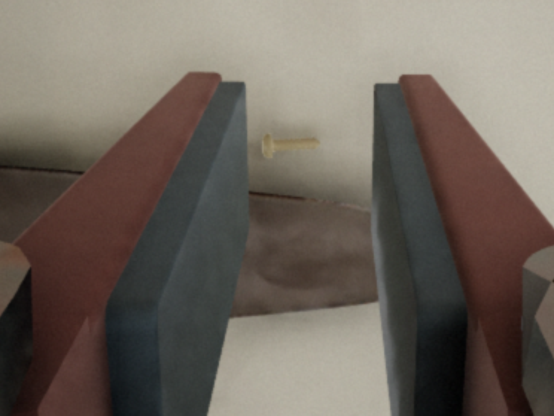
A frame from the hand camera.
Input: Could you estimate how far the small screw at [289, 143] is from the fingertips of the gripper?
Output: Roughly 3.9 centimeters.
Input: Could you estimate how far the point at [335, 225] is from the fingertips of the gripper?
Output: Roughly 3.8 centimeters.
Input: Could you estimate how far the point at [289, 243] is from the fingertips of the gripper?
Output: Roughly 3.9 centimeters.
